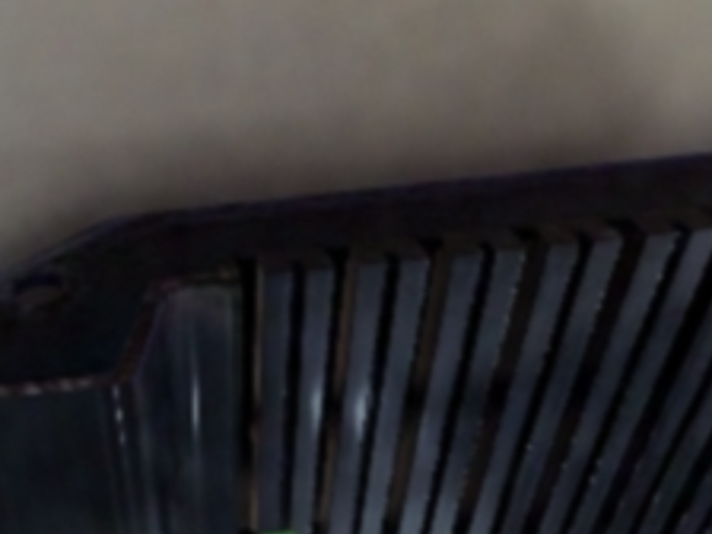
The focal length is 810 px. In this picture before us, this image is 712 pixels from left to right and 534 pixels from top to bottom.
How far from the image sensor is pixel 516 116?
0.168 meters

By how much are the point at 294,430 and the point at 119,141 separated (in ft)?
0.214

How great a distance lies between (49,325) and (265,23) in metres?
0.063

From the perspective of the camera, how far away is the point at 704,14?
0.168m

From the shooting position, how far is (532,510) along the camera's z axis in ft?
0.650

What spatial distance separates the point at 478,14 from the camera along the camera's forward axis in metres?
0.155

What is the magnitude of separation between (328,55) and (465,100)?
0.027 metres

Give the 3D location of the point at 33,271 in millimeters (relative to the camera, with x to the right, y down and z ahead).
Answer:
(-56, 0, 135)

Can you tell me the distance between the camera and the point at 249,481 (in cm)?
20.3

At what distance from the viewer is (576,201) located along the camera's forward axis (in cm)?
16.5

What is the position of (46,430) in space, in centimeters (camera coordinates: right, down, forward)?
(-4.6, 2.4, 11.2)

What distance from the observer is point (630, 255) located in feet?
0.525

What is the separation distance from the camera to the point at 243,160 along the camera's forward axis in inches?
6.13

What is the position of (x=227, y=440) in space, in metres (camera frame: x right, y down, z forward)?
(-0.025, 0.034, 0.156)

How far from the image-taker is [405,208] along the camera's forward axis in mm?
160
